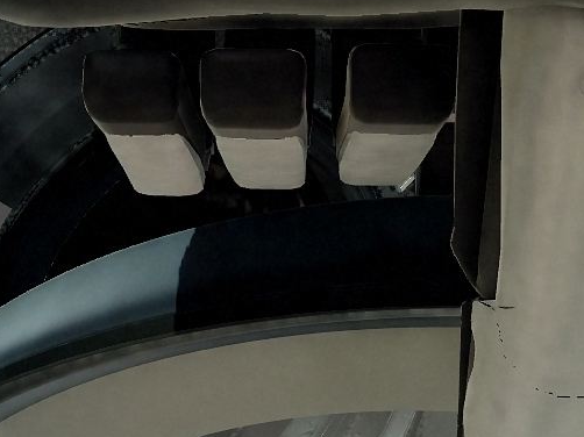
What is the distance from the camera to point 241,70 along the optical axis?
0.09 m

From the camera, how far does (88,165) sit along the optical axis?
364 mm

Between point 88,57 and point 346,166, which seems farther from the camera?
point 346,166

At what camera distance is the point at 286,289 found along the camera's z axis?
0.475 ft

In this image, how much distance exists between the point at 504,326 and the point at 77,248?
815 millimetres

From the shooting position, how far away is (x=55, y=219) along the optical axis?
1.170 feet

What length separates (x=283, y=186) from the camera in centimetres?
13.2

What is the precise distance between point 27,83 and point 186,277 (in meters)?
0.22

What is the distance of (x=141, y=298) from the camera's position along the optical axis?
0.16m

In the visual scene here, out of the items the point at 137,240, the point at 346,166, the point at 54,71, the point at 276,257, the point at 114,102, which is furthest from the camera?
the point at 137,240

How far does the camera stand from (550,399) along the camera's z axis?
80mm

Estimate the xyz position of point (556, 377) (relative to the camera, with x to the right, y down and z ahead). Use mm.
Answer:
(32, 19, 77)

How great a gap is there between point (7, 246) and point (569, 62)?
13.71 inches

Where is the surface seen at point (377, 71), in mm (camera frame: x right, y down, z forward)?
(11, -19, 84)

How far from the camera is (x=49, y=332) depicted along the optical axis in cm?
16.6

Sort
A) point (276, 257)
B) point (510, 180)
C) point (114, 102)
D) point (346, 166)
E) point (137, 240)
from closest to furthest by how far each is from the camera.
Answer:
point (510, 180) < point (114, 102) < point (346, 166) < point (276, 257) < point (137, 240)

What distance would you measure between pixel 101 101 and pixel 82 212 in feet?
0.94

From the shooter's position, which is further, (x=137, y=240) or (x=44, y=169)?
(x=137, y=240)

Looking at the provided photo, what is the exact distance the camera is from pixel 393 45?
8.5cm

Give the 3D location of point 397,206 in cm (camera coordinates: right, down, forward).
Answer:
(2.6, -0.3, 15.6)

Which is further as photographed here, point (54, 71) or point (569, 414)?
point (54, 71)

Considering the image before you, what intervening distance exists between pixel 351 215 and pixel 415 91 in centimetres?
7.4

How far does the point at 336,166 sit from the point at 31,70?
246 millimetres
